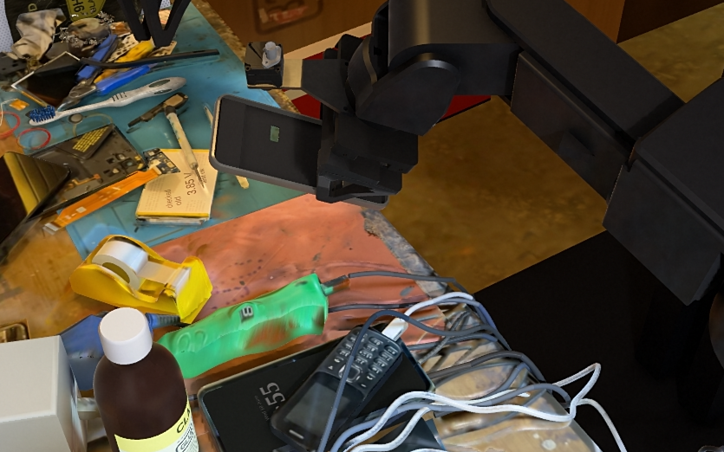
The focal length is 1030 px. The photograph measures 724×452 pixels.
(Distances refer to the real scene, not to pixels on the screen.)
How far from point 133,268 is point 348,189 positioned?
0.592ft

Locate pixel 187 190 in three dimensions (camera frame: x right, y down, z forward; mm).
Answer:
(-157, -32, 931)

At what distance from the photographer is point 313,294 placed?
2.585 feet

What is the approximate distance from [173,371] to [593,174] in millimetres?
295

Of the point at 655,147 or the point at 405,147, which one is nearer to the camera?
the point at 655,147

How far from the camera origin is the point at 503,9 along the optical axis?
658 millimetres

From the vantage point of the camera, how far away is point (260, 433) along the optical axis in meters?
0.73

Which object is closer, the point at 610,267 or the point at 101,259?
the point at 101,259

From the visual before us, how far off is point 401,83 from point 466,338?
0.23 m

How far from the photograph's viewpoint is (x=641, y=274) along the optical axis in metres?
1.64

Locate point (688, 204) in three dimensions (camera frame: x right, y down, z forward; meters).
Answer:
(0.182, -0.012, 0.567)

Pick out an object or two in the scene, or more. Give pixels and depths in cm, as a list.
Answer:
- brown bottle (152, 416): 63.5 cm
- yellow tape dispenser (126, 258): 81.2 cm
- black curved strip (134, 63): 104.8 cm
- blue handled pliers (112, 84): 103.6 cm

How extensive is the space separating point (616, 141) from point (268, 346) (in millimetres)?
315

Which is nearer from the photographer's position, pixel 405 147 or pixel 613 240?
pixel 405 147

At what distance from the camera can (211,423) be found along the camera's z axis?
736mm

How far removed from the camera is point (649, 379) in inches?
58.91

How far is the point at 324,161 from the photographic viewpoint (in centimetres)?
74.4

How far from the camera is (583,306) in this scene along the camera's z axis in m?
1.60
